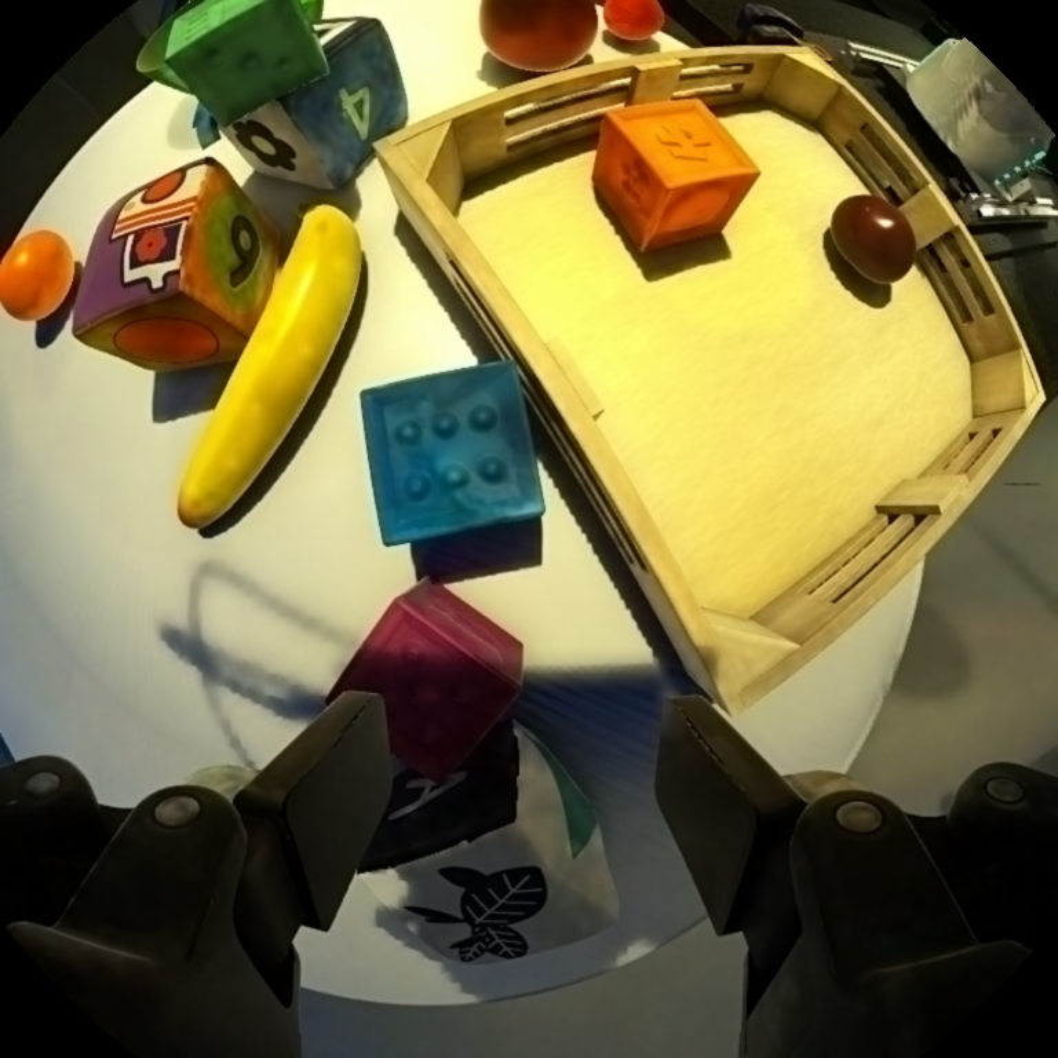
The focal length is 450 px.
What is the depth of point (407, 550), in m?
0.198
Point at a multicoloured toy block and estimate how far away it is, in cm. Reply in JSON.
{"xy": [183, 261], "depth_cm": 11.9}
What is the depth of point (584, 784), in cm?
20.3
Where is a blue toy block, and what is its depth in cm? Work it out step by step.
Pixel: (420, 437)
Endpoints: (369, 468), (531, 436)
Size in the image = √((531 − 369)² + (468 − 436)²) = 165 px
True size ≈ 5.4 cm
Depth = focal length × true size / size in the image = 450 × 5.4 / 165 = 14.7 cm
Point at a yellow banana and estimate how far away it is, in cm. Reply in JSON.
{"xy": [321, 273], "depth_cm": 15.8}
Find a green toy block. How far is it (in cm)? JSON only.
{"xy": [254, 95], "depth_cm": 10.3}
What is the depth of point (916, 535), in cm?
15.0
